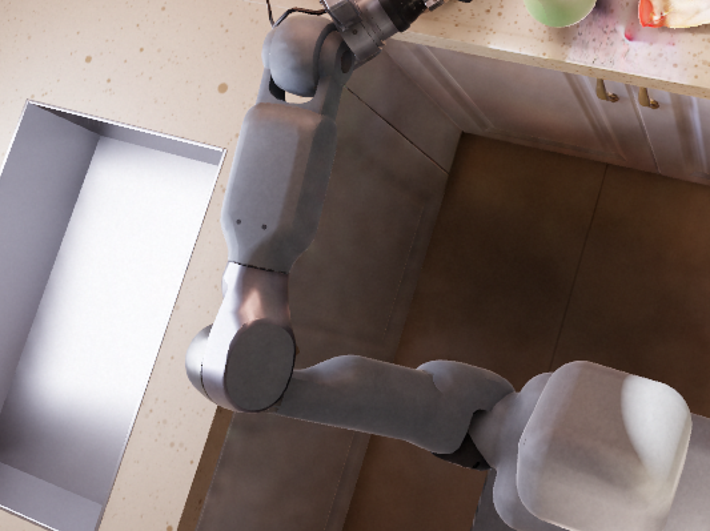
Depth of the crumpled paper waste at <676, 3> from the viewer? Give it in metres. 1.19 meters.
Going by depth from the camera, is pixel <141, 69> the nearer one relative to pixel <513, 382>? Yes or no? Yes.
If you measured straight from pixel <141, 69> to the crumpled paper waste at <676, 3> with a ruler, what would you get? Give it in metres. 0.80 meters.
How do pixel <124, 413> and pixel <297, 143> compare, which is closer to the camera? Pixel <297, 143>.
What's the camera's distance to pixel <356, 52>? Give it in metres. 1.08 meters.
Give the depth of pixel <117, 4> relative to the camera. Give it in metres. 1.55 meters.
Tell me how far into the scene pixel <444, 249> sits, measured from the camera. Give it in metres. 2.12 meters.
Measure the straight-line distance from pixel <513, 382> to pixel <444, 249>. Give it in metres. 0.32 meters.
